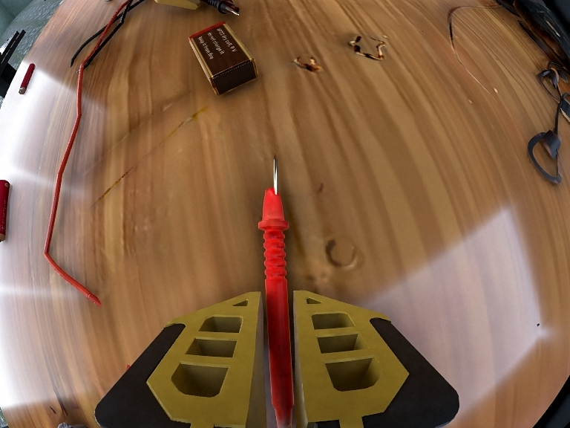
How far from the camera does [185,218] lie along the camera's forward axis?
0.106 m

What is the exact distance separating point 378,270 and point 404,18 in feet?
0.573

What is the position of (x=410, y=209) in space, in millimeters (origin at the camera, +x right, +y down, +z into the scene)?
(54, -2, 100)

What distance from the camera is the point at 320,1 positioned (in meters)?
0.137

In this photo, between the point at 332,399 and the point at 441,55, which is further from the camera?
the point at 441,55

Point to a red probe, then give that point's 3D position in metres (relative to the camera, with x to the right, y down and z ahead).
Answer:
(279,345), at (-0.002, 0.047, 0.082)

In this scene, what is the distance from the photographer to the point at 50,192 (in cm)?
11.6

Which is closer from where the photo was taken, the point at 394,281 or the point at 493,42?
the point at 394,281

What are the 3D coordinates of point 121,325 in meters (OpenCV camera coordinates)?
(-0.080, 0.054, 0.096)

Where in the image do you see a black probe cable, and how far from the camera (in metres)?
(128, 7), 0.149 metres

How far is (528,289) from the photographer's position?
85 millimetres

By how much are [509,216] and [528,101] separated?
4.14 inches

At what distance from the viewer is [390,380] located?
3.6 centimetres

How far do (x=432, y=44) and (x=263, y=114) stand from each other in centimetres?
12.8

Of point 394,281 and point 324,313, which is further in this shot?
point 394,281

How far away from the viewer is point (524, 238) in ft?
0.298

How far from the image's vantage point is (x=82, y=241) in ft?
0.350

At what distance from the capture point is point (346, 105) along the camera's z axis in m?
0.113

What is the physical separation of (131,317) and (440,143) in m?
0.172
